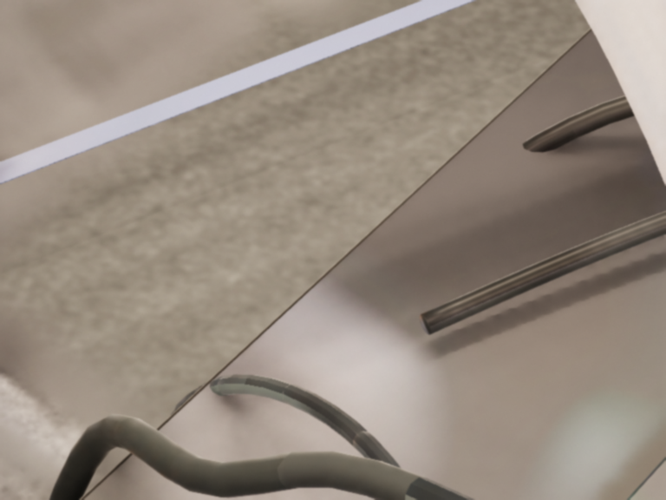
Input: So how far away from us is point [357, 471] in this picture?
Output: Maybe 55.3cm.
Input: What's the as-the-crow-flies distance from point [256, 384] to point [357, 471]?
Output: The distance is about 9.3cm.
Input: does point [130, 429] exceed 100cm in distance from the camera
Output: no
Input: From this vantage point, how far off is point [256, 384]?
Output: It's 64.2cm away.
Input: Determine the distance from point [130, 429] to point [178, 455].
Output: Roughly 2.8cm.
